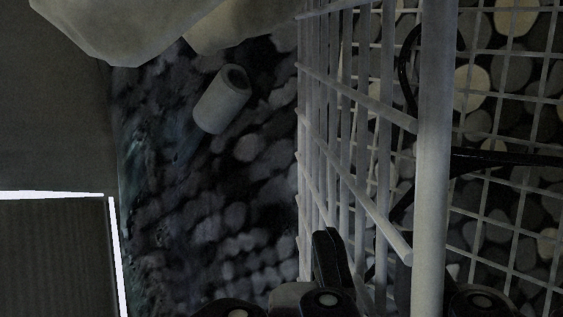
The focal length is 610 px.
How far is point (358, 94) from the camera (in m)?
0.168
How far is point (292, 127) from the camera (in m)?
0.788
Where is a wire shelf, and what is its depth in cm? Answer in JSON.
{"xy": [435, 151], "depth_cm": 11.5}
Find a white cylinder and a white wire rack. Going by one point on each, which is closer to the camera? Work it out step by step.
White cylinder: pixel (218, 96), depth: about 92.2 cm
White wire rack: pixel (556, 9), depth: about 35.6 cm
Comparison: 35.6 < 92.2
Closer: white wire rack
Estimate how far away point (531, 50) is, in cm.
53.2
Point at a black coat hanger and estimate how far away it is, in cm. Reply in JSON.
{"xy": [473, 163], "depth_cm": 39.8}
